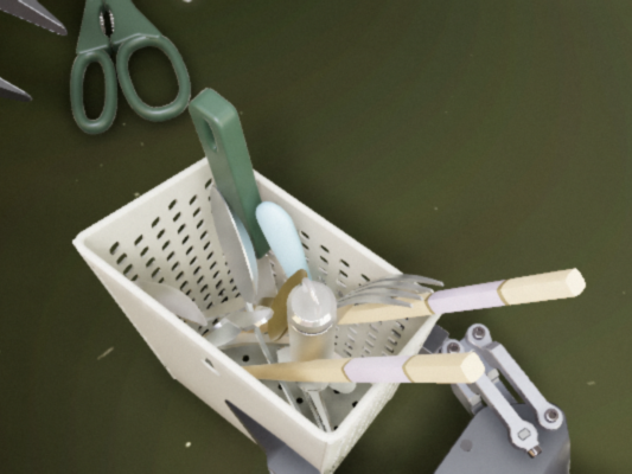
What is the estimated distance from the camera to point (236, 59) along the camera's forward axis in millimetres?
553

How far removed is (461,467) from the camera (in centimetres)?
35.9

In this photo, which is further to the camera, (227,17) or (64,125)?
(227,17)

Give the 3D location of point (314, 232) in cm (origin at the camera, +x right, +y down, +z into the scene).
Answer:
(0.0, -0.2, 36.5)

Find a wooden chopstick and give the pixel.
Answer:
(546, 288)

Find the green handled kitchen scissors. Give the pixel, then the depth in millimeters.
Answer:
[131, 39], 546 millimeters

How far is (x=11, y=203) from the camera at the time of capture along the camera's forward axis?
20.08 inches

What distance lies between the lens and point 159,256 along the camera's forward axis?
37.3 centimetres

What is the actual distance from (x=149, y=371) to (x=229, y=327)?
0.069 meters

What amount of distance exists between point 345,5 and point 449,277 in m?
0.196

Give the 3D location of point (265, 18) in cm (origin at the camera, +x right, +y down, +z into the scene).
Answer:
(-3.2, -13.9, 56.7)

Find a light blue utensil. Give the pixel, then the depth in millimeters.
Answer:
[283, 250], 376 millimeters

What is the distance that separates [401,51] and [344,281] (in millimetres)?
223

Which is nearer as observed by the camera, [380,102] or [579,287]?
[579,287]

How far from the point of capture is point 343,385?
1.458ft

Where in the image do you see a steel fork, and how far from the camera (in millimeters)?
(378, 283), 338 millimeters

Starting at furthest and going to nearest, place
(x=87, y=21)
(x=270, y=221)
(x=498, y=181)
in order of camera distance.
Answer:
(x=87, y=21)
(x=498, y=181)
(x=270, y=221)

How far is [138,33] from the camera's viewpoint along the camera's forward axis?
54.7cm

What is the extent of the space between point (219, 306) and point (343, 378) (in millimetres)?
133

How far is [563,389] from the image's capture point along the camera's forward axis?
465 millimetres

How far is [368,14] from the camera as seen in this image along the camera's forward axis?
0.568m
